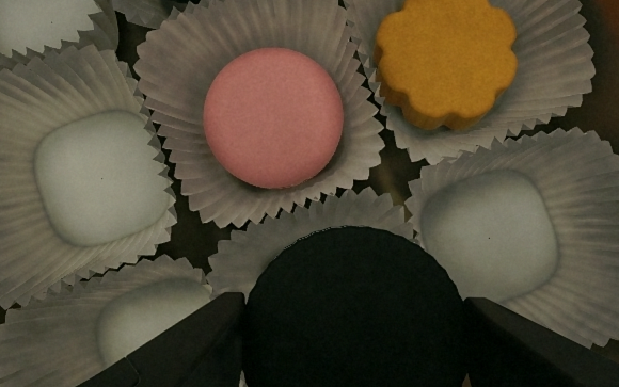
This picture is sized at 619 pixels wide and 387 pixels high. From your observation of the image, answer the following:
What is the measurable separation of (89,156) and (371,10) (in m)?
0.10

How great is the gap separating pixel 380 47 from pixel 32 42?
11.2 cm

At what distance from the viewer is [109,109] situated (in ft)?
0.56

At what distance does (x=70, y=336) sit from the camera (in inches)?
6.24

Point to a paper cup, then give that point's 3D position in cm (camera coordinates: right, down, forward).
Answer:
(61, 232), at (-8.0, 1.3, 17.0)

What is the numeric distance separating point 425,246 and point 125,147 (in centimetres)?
10.2

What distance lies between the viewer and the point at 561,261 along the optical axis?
0.17m

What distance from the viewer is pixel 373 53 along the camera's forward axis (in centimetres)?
16.7

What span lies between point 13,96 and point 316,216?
0.09m

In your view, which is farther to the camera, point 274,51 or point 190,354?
point 274,51

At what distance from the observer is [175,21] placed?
137 millimetres

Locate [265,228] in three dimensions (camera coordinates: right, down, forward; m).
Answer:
(-0.012, 0.010, 0.146)

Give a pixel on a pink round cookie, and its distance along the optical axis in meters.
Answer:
[276, 124], 0.152 meters

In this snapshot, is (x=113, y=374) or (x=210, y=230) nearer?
(x=113, y=374)

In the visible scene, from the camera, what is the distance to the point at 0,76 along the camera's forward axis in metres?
0.14

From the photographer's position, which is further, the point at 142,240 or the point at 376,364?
the point at 142,240

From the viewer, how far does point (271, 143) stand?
152mm

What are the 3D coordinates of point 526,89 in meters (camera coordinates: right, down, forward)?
(0.066, -0.032, 0.161)

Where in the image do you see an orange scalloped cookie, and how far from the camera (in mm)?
(445, 41), 154 mm

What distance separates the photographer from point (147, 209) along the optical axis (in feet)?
0.56
